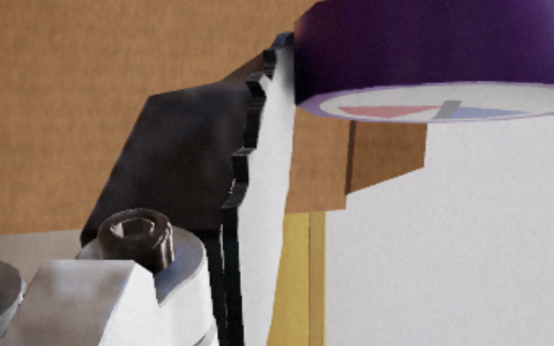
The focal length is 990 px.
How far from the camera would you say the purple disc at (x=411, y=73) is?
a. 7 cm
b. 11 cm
b. 11 cm
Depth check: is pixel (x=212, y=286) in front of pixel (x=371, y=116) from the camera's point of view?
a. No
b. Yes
b. Yes
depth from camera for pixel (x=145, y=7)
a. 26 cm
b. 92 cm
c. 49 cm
a. 26 cm
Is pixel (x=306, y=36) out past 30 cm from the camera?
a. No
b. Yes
a. No
